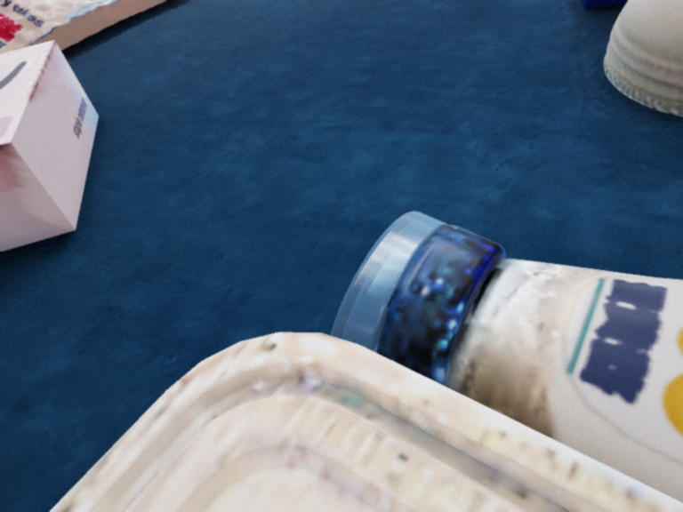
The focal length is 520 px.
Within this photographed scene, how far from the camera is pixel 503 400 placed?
0.126 m

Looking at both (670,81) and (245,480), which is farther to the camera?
(670,81)

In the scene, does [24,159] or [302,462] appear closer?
[302,462]

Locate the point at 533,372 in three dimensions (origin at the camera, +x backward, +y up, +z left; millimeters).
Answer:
(-123, -27, -45)

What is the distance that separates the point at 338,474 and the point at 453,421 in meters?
0.021

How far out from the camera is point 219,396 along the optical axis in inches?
4.14

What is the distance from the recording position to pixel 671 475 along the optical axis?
10.5 cm

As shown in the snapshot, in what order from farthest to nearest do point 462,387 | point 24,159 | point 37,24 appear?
point 37,24 → point 24,159 → point 462,387

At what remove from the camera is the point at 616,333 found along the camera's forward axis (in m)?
0.121

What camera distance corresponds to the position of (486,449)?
0.086m

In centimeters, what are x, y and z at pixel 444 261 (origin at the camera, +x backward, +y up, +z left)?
(-14.0, -0.2, -2.8)

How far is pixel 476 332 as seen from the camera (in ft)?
0.436

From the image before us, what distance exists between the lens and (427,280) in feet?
0.451

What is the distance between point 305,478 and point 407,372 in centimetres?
2.6

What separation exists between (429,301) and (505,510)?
6.4 cm

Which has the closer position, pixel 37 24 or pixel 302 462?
pixel 302 462

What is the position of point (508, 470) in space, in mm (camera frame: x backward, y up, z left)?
(-84, -34, -27)

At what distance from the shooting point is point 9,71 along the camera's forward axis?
0.970 feet

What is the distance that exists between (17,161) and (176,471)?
0.205 metres

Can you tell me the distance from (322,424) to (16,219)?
0.232 metres

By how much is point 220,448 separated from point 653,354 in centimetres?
9.4

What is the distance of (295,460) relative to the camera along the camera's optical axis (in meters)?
0.089

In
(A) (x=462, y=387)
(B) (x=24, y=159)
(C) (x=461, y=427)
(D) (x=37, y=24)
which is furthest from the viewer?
(D) (x=37, y=24)
